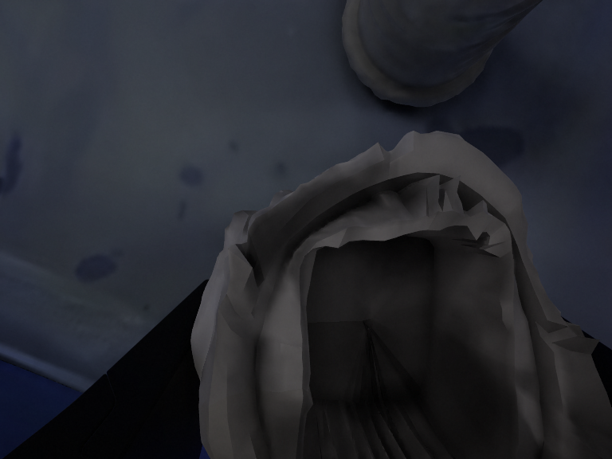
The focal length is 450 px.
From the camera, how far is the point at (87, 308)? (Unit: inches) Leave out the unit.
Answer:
8
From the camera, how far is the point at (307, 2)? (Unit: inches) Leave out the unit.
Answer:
8
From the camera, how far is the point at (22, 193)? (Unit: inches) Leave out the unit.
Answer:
8
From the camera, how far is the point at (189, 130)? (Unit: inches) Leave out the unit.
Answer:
8
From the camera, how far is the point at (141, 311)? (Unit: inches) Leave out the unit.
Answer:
8
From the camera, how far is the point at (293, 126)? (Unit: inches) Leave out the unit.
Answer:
8
